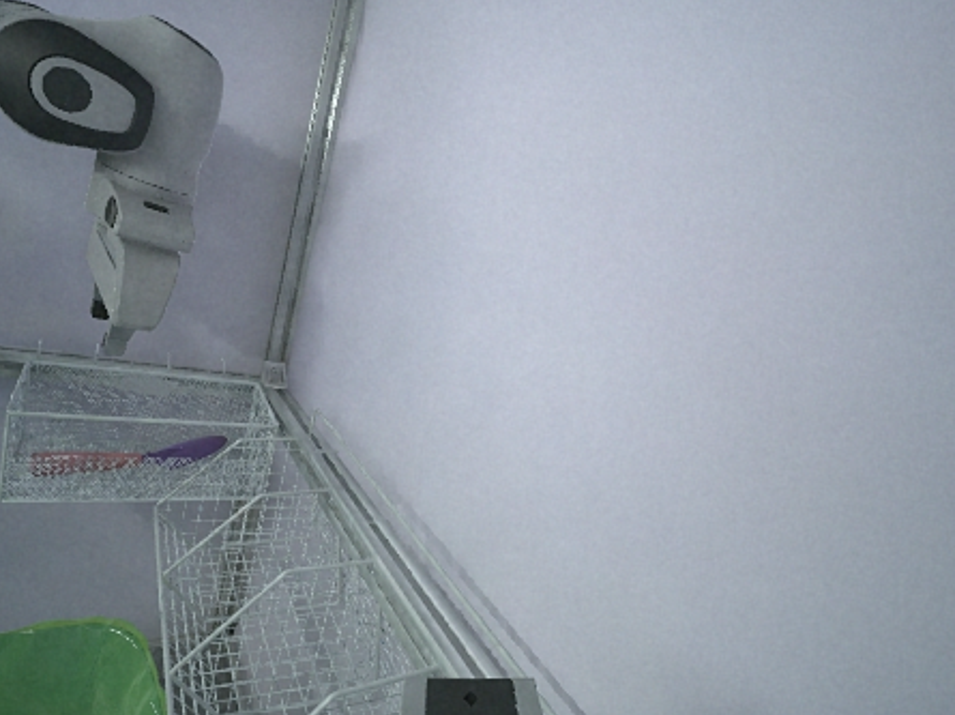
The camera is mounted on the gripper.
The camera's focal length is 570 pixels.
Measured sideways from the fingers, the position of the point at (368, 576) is 0.065m to the left.
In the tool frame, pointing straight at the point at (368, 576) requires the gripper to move down.
